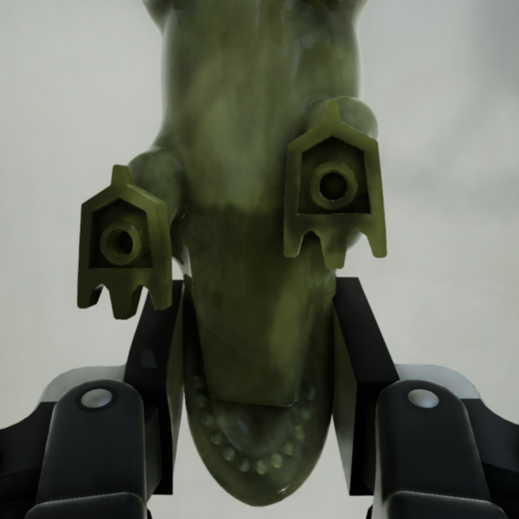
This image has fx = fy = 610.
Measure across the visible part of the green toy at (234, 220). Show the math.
Actual span ≈ 4.5 cm
Edges: (80, 220), (385, 220)
Span in the image = 385 - 80 = 305 px
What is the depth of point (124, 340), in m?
0.23
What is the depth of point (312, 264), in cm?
11.1
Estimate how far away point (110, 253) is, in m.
0.09
